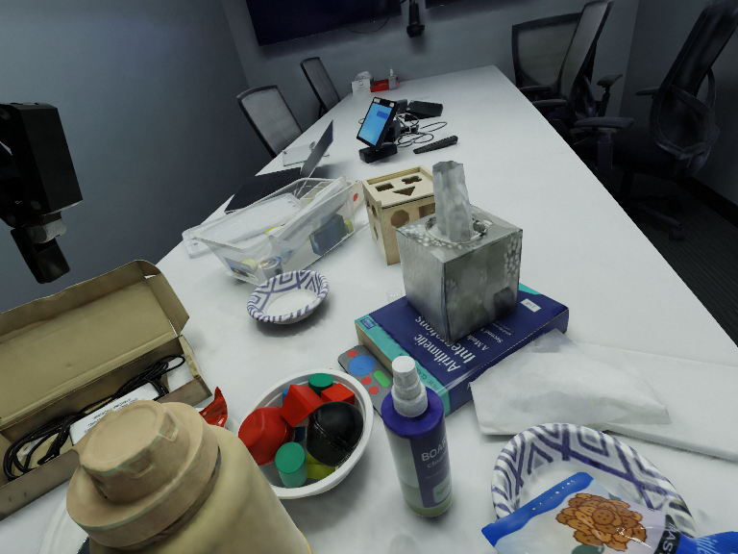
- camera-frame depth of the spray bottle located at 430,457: 30.2 cm.
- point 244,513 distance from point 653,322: 55.6 cm.
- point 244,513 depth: 21.2 cm.
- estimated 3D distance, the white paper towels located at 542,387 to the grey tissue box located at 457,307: 12.8 cm.
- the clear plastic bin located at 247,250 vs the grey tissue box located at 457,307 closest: The grey tissue box.
